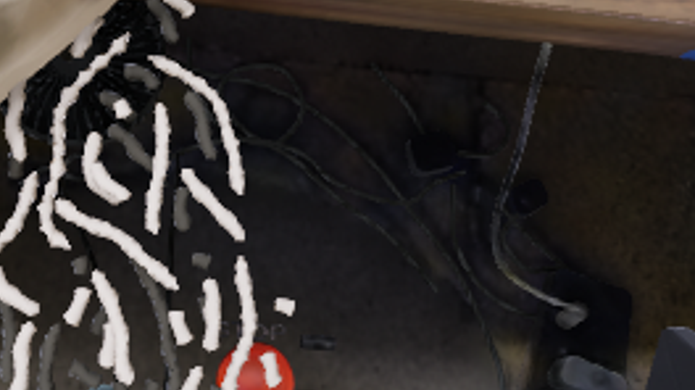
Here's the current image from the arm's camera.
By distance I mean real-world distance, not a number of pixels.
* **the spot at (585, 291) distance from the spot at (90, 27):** 1.014 m.
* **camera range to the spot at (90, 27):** 0.245 m.
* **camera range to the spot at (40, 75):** 1.097 m.
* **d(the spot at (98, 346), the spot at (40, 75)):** 0.317 m.
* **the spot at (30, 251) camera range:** 1.094 m.
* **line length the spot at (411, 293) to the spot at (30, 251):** 0.448 m.
